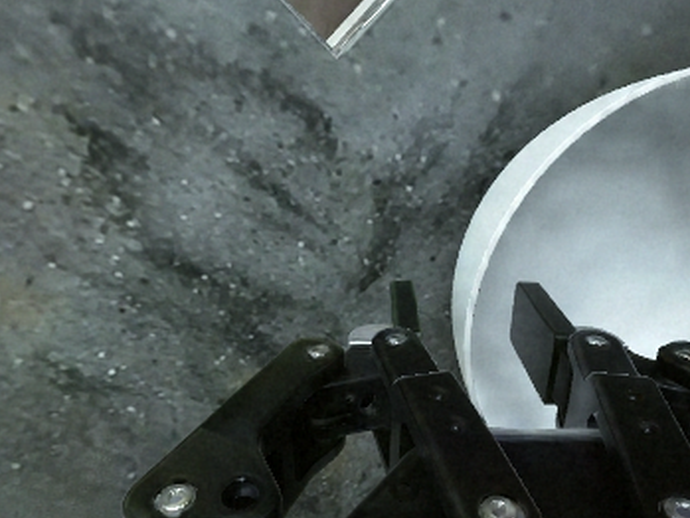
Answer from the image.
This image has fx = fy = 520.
How far off is the spot at (x=333, y=473) from the spot at (x=60, y=402), in millimeters? -> 133
Where along the depth axis is the spot at (x=256, y=489), counting from the camera, in millimeters? -> 81
Between the spot at (x=341, y=216) and the spot at (x=333, y=473), which is nearer the lens? -> spot at (x=341, y=216)
